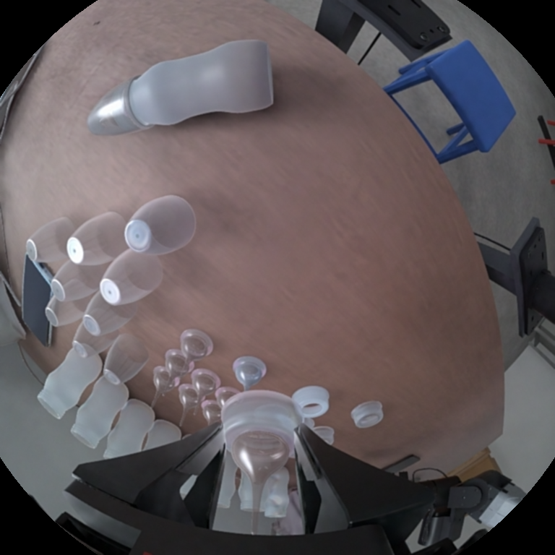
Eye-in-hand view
what depth is point (x=223, y=84) at
Measure in inches. A rough figure will do.
=> About 4 inches
what depth is point (x=230, y=201) at
Measure in inches. A rough figure will do.
=> About 6 inches
what depth is the bottle at (x=223, y=82) at
Measure in inches. A rough figure will do.
=> About 4 inches
what depth is point (x=263, y=27) at
Measure in inches. A rough figure will do.
=> About 4 inches
what depth is the stool at (x=483, y=132) at
Measure in inches. A rough figure will do.
=> About 13 inches
what depth is the white collar ring at (x=263, y=411) at
Measure in inches. A rough figure will do.
=> About 3 inches
camera to point (x=148, y=367) distance pls
Measure in inches. A rough figure will do.
=> About 9 inches
What's the range from the camera to point (x=337, y=68), in inches? A rough figure will do.
=> About 5 inches
